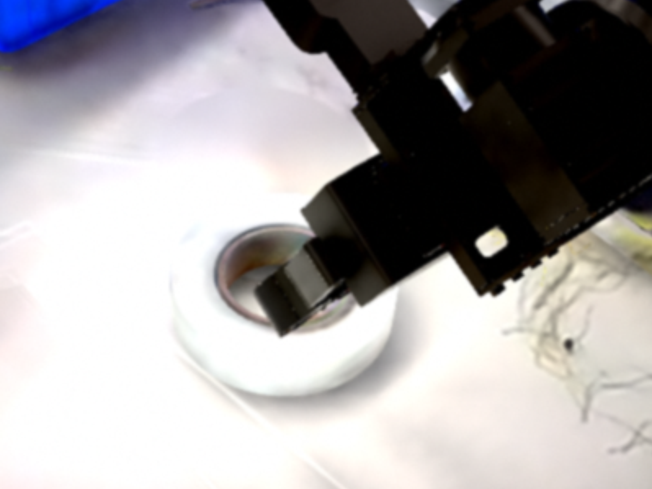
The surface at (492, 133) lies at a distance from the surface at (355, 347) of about 28.1 cm.
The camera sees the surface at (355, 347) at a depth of 71.4 cm.
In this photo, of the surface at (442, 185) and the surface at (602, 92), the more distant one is the surface at (442, 185).
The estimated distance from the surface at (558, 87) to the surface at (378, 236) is 11.6 cm.
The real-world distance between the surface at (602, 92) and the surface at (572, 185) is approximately 3.8 cm.
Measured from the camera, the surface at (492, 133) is 45.6 cm away.
